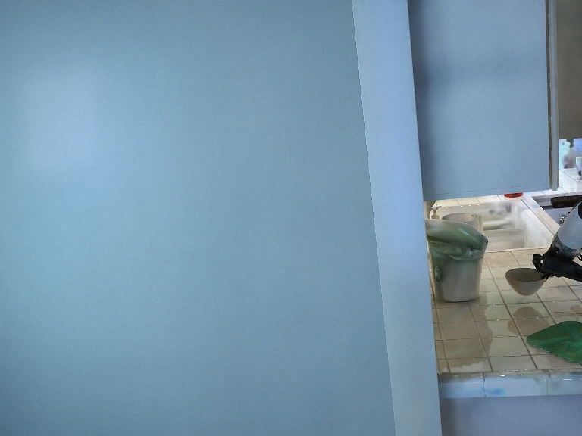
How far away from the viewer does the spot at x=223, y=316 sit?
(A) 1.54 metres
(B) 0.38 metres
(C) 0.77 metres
A
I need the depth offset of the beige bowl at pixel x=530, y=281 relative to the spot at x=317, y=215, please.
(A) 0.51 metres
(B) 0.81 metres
A
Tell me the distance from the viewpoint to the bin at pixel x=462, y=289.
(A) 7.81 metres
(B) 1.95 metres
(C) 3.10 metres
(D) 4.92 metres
B
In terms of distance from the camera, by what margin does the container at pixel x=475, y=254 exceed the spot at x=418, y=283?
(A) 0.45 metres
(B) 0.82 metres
A
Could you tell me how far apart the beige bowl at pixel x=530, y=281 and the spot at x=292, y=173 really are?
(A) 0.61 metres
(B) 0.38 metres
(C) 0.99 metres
C
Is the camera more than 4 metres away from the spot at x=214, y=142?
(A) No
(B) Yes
A
